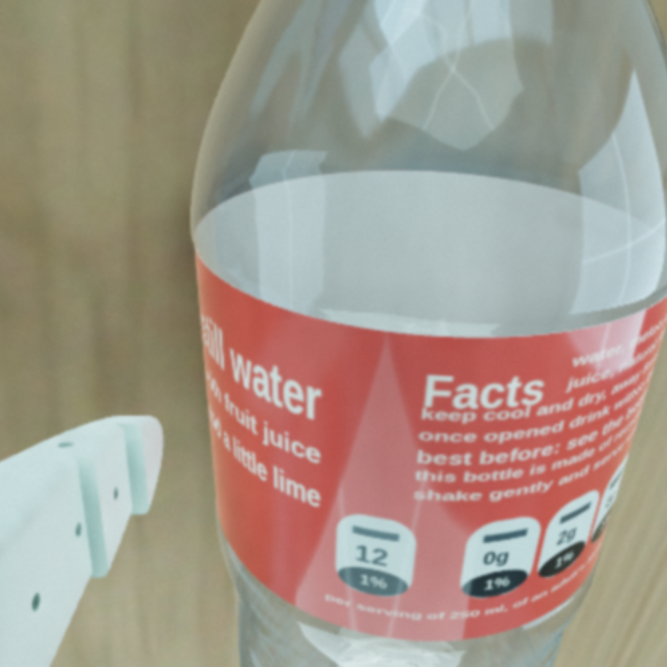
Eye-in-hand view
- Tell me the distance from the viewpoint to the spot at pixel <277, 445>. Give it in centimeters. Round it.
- It's 8 cm away.
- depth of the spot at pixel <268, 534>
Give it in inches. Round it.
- 4 in or so.
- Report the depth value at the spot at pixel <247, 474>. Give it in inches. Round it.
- 3 in from the camera.
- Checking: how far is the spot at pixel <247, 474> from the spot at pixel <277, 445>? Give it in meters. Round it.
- That's roughly 0.01 m.
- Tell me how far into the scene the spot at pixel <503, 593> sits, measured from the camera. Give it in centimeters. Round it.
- Its depth is about 9 cm.
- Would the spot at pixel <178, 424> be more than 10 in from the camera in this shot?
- Nope
